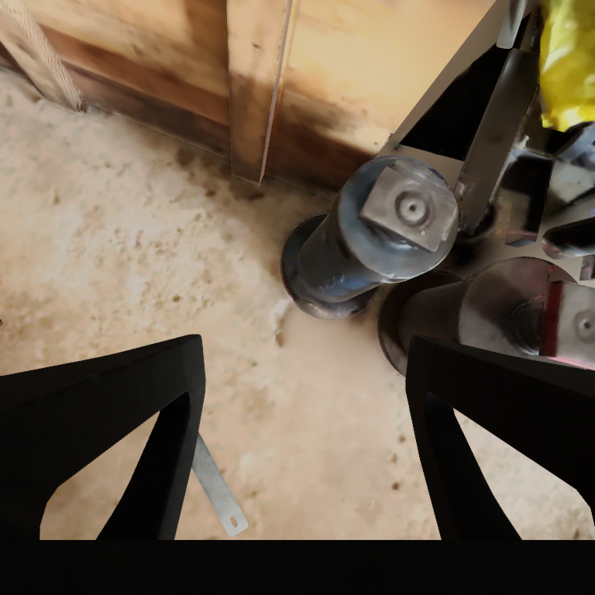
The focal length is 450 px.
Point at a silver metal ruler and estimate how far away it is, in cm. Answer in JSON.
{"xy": [212, 481], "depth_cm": 56.6}
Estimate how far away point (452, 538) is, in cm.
7.6
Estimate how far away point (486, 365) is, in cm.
6.2
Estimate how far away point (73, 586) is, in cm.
2.0
